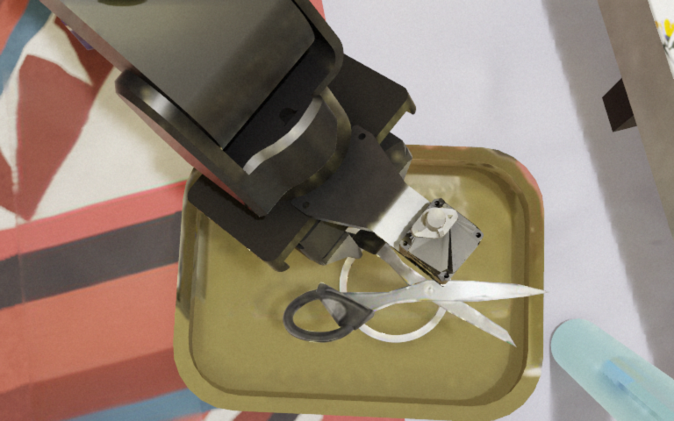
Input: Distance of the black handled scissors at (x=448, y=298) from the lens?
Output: 488 mm
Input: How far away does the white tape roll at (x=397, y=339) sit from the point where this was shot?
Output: 643 mm
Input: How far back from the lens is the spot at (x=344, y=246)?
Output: 435 mm
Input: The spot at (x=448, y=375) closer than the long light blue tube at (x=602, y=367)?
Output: No
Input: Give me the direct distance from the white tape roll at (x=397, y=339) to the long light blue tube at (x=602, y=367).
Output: 155 mm
